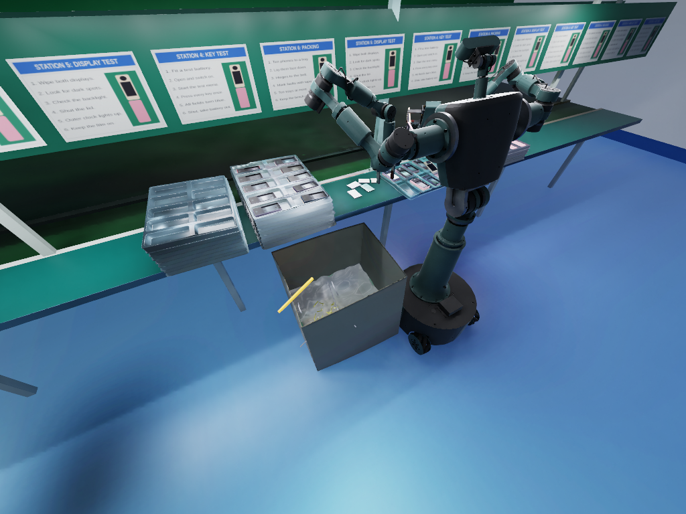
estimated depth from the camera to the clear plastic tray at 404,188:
138 cm
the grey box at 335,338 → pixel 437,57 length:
147 cm
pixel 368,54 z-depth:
107 cm
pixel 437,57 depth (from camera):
122 cm
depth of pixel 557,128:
199 cm
